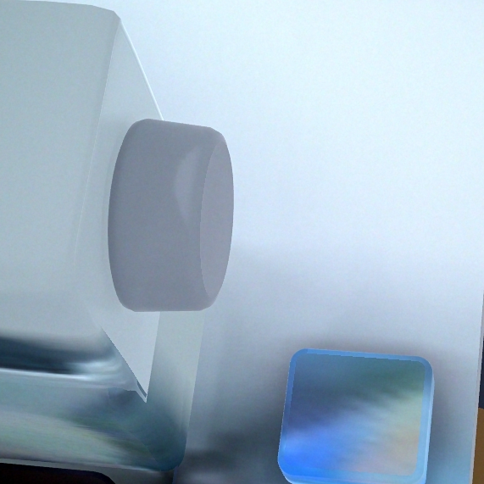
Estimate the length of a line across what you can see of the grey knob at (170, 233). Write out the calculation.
Actual span ≈ 7.4 cm
Opposite edges: (170, 121), (170, 311)
Span in the image = 311 - 121 = 190 px
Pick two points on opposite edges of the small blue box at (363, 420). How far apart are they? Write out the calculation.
Actual span ≈ 6.9 cm
Opposite edges: (283, 414), (430, 426)
Span in the image = sqrt((430 - 283)^2 + (426 - 414)^2) = 147 px
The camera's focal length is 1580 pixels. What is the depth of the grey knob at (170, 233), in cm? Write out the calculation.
Depth = focal length * actual span / span in the image = 1580 * 7.4 / 190 = 61.5 cm
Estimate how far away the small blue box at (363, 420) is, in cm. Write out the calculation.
Depth = focal length * actual span / span in the image = 1580 * 6.9 / 147 = 74.2 cm
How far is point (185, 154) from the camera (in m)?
0.597
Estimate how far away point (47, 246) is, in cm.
55.9
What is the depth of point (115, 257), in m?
0.594
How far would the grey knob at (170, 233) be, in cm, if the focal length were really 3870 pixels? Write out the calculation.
Depth = focal length * actual span / span in the image = 3870 * 7.4 / 190 = 150.7 cm
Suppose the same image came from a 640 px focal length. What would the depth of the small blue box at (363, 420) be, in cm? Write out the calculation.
Depth = focal length * actual span / span in the image = 640 * 6.9 / 147 = 30.0 cm
